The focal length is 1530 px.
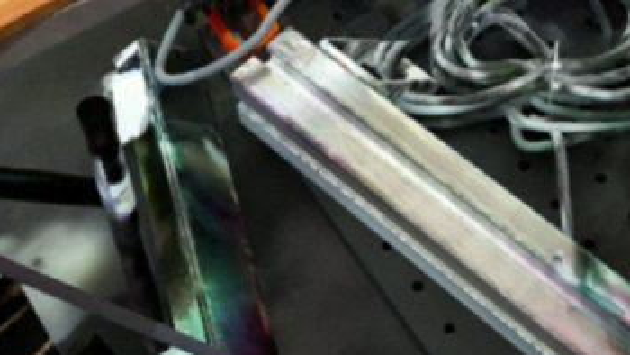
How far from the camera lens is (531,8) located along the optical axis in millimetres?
766

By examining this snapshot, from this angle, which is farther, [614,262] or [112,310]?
[614,262]

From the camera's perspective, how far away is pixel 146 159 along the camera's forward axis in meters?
0.736

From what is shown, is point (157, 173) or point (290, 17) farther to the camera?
point (290, 17)

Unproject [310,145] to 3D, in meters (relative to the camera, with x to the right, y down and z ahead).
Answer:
(-0.002, -0.015, 0.693)

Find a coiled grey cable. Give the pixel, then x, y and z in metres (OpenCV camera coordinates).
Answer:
(542, 76), at (0.107, -0.047, 0.711)

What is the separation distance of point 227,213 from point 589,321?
0.623ft

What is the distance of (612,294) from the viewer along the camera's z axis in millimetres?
632

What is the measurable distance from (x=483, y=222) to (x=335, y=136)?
7.8 centimetres

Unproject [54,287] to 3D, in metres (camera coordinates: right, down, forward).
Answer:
(-0.081, 0.034, 0.480)

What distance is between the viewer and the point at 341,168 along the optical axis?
0.683m

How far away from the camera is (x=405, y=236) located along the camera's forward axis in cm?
68.5

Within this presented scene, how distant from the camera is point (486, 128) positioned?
73.0 centimetres

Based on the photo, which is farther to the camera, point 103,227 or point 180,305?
point 103,227

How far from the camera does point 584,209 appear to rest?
0.701 metres

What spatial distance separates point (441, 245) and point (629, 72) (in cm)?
13.8

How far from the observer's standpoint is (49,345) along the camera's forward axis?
0.619 m

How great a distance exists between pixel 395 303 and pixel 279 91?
0.112m
